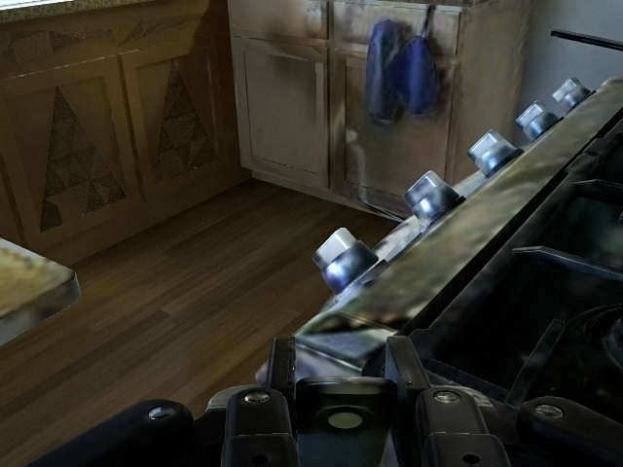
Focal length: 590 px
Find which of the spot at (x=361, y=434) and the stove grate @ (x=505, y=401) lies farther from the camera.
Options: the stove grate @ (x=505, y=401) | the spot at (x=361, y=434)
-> the stove grate @ (x=505, y=401)
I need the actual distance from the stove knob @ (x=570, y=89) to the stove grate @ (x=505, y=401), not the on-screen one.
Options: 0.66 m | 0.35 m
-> 0.66 m
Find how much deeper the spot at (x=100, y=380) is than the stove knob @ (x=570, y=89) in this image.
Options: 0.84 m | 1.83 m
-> 0.84 m
